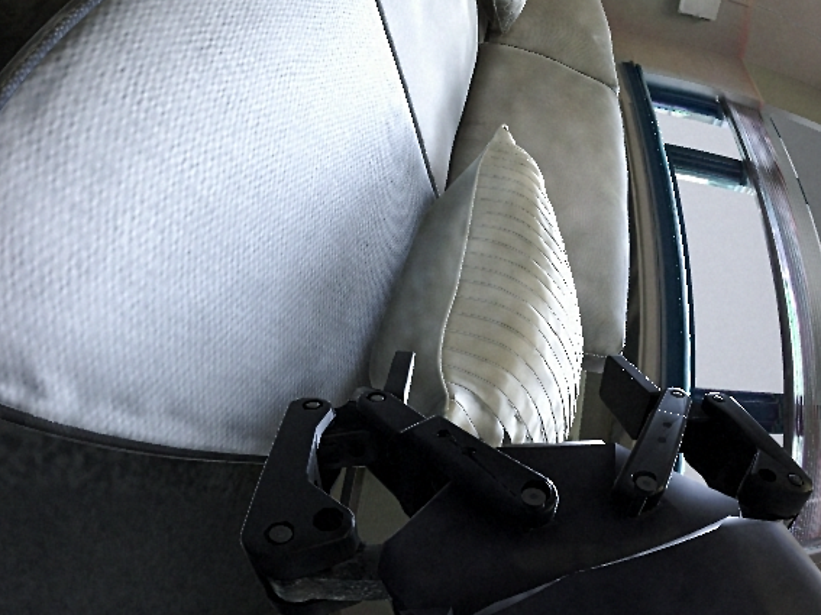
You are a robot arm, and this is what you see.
Measured at the fingertips, my distance to the spot at pixel column 504, row 230 is 10.8 centimetres.
From the lens, the spot at pixel column 562, row 278 is about 25.1 centimetres away.
For alignment with the spot at pixel column 562, row 278, the direction of travel is right.
The distance from the camera to the spot at pixel column 495, row 214 comes out to 25.0 centimetres.
Looking through the wrist camera, the vertical separation between the gripper's forward line and the spot at pixel column 562, row 278 is 1.8 centimetres up.
